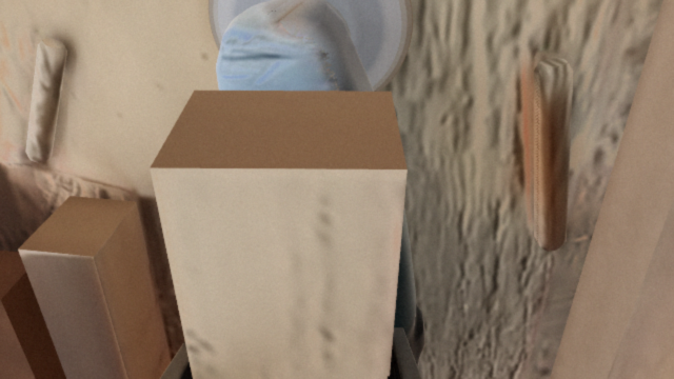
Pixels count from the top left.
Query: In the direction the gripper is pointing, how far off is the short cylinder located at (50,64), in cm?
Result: That'd be 12.8 cm.
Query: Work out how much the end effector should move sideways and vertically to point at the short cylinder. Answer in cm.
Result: 13.4 cm to the left and 9.2 cm up, then it's aligned.
